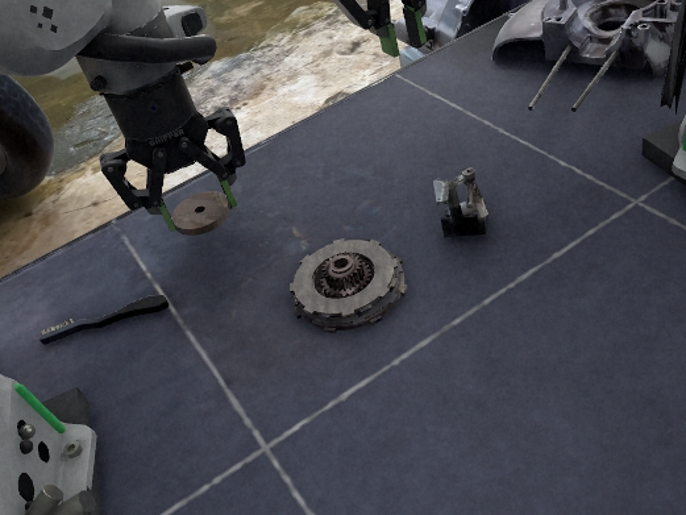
* **nearer the camera, the spot at (24, 120) or the small brown metal disc at (207, 212):** The small brown metal disc at (207, 212)
* **distance the small brown metal disc at (207, 212) to the spot at (551, 307):** 37.3 centimetres
* **real distance the grey metal mechanism at (474, 207) to the single grey clutch ring at (381, 306):** 14.0 centimetres
* **depth to the grey metal mechanism at (474, 207):** 69.6 centimetres
* **camera depth of the single grey clutch ring at (381, 306):** 65.2 centimetres
* **larger camera distance the spot at (134, 237) or the black handled wire brush at (145, 307):** The spot at (134, 237)
* **line length the black handled wire brush at (145, 307) to the spot at (134, 237):** 13.9 centimetres
* **sensor-to-spot at (551, 307) distance:** 61.5 centimetres
